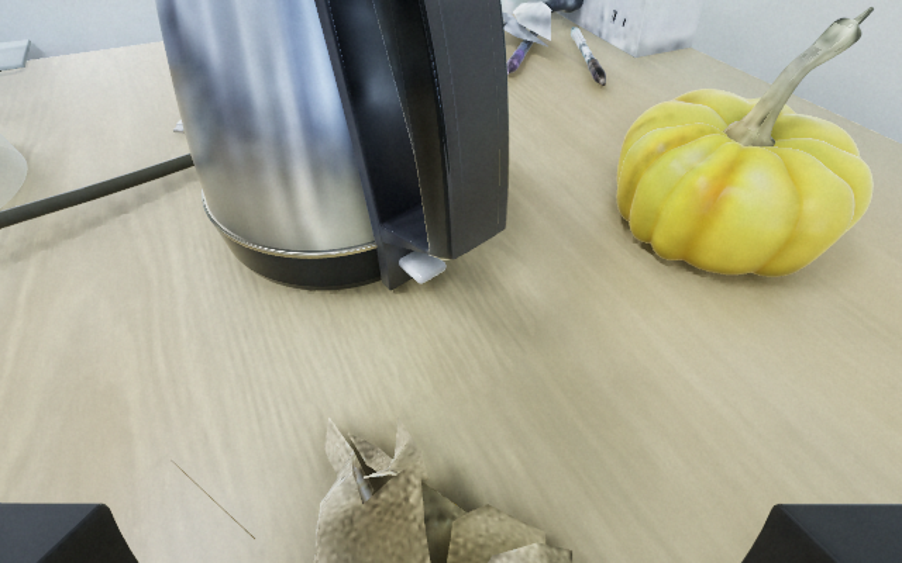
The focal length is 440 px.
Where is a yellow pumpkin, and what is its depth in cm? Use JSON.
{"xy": [681, 165], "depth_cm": 22.2}
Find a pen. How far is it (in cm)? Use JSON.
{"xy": [579, 41], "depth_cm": 46.3}
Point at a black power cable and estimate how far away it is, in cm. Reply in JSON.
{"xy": [161, 168], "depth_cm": 28.6}
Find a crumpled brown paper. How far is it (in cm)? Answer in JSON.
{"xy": [348, 531], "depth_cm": 12.7}
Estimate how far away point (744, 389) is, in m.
0.20
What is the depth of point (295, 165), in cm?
18.3
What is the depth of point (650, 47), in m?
0.46
